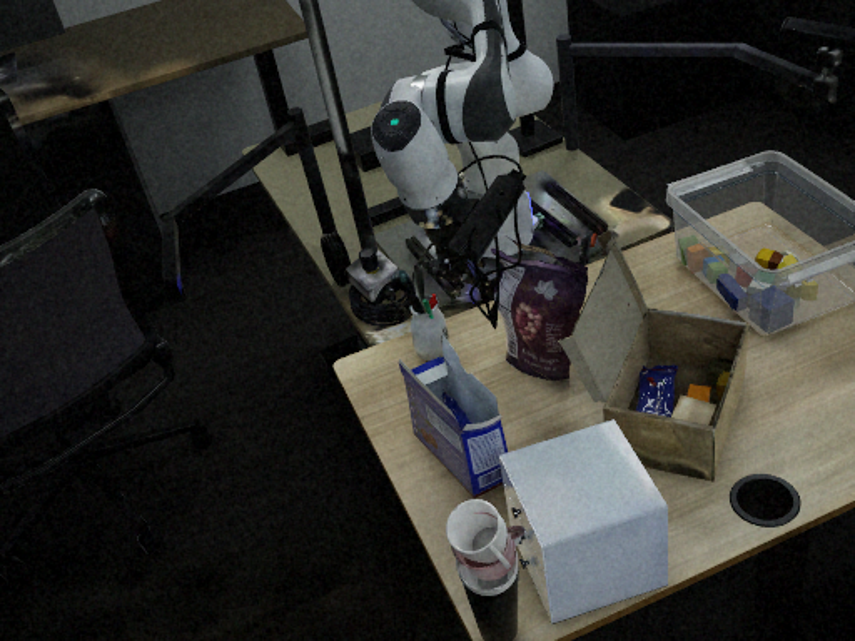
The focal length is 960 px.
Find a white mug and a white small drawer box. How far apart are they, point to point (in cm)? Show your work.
White mug: at (486, 531), depth ~ 114.0 cm
White small drawer box: at (566, 538), depth ~ 115.6 cm
Offset across the image ~ 9.8 cm
Depth offset = 115.6 - 114.0 = 1.6 cm
Distance = sqrt(offset across the image**2 + depth offset**2) = sqrt(9.8**2 + 1.6**2) = 9.9 cm
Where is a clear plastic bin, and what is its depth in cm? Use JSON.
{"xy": [765, 196], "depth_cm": 180.3}
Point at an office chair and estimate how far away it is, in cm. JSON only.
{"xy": [49, 361], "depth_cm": 220.2}
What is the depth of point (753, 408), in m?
1.486
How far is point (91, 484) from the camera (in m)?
2.811
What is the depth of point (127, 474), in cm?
281.9
